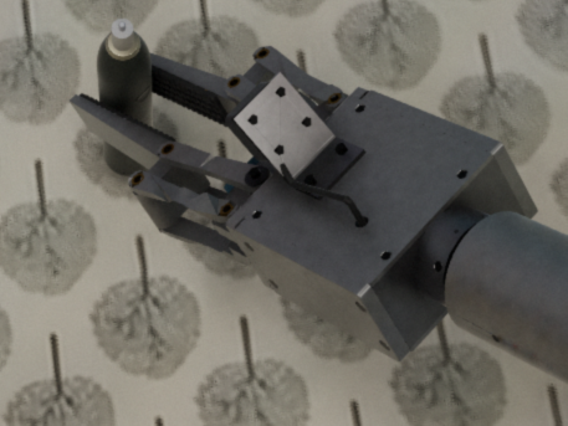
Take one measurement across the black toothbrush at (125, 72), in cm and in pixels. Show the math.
True span ≈ 2.4 cm
Opposite edges: (97, 73), (151, 72)
Span in the image = √((151 − 97)² + (73 − 72)²) = 54 px
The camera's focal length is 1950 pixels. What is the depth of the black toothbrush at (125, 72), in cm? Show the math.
Distance = focal length × true span ÷ span in the image = 1950 × 2.4 ÷ 54 = 86.7 cm
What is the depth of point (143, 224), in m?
0.950
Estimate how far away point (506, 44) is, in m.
0.980
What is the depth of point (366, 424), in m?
0.908
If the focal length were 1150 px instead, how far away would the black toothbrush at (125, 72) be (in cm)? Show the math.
Distance = focal length × true span ÷ span in the image = 1150 × 2.4 ÷ 54 = 51.1 cm
